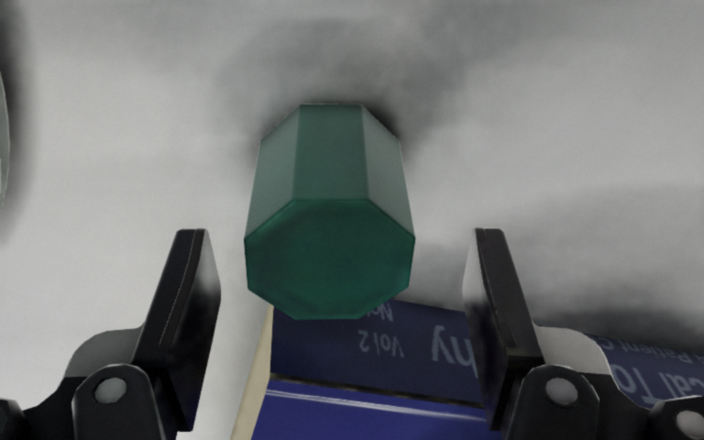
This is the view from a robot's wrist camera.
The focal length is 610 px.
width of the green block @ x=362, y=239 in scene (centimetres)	3.6
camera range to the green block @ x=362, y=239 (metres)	0.132
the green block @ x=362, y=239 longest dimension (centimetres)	5.3
